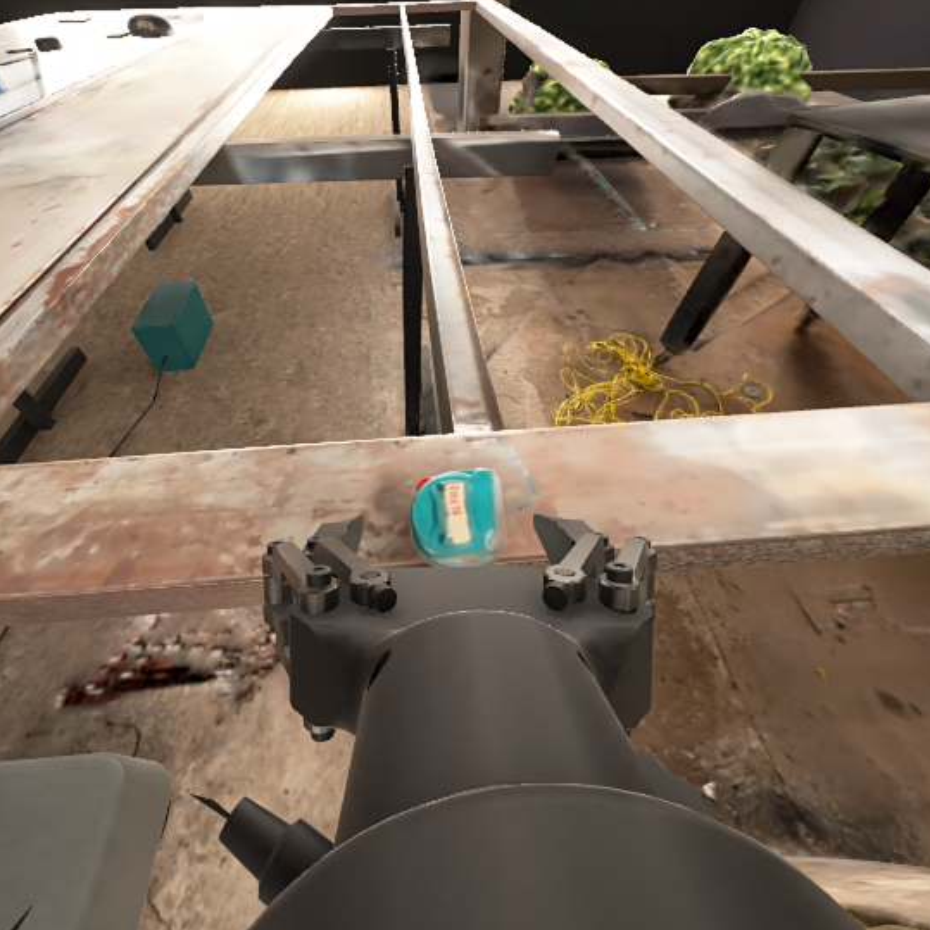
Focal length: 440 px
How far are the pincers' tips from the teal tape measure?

2.5 cm

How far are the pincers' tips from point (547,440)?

13.7 cm

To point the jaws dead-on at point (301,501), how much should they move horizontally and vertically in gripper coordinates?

left 9.7 cm, down 1.1 cm

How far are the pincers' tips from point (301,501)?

12.1 cm

